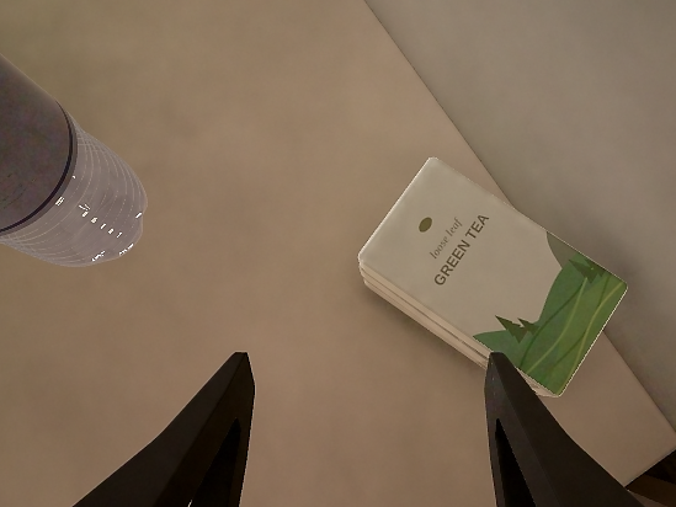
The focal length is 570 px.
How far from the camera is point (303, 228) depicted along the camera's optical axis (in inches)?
12.49

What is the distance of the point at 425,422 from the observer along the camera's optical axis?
28.9 centimetres

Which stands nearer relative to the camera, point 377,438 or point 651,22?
point 651,22

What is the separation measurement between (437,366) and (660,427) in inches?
4.65

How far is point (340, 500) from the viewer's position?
0.285 m

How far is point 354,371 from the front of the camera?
29.8cm

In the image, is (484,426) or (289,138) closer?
(484,426)

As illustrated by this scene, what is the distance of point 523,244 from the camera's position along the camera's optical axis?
0.751ft

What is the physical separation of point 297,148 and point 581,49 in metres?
0.181

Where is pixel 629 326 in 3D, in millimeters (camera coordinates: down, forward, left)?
(35, 260, -140)

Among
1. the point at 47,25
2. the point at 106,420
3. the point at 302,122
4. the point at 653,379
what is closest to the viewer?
the point at 653,379

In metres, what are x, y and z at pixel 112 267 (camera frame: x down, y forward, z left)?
(0.008, 0.322, 0.123)

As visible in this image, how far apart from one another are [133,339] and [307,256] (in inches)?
4.01

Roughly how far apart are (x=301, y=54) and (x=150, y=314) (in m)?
0.173

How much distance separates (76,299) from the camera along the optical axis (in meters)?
0.320

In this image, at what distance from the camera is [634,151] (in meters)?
0.183

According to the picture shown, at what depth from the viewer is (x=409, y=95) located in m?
0.329
